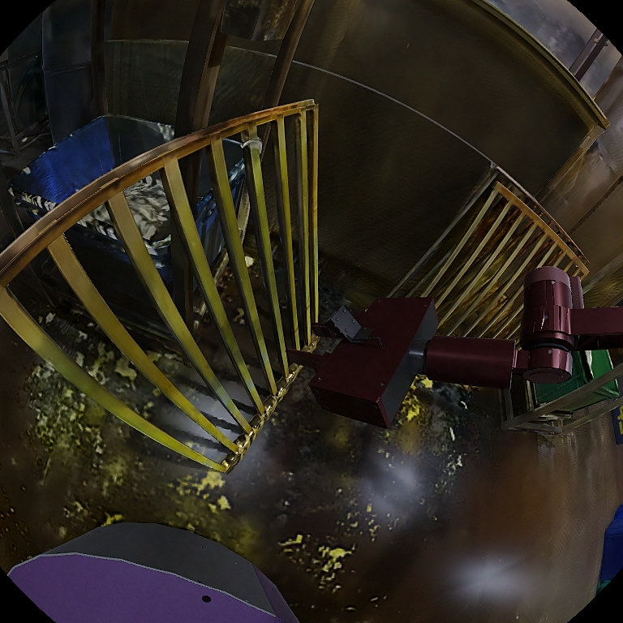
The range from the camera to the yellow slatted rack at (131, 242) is 7.5 inches.
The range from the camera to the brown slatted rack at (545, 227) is 20.4 inches.
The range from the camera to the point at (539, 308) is 7.3 inches.
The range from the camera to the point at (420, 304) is 12.3 inches.
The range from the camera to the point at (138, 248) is 7.8 inches.
